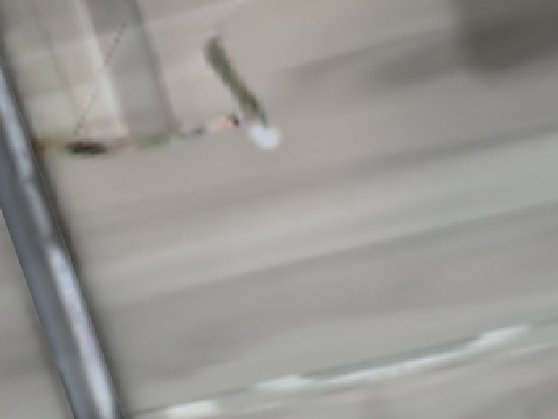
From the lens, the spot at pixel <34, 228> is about 40.2 cm away.
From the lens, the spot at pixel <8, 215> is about 40.2 cm away.
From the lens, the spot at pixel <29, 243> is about 40.2 cm away.
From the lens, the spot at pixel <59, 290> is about 40.6 cm away.
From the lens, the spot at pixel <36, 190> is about 40.4 cm away.
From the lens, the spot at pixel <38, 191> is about 40.4 cm away.
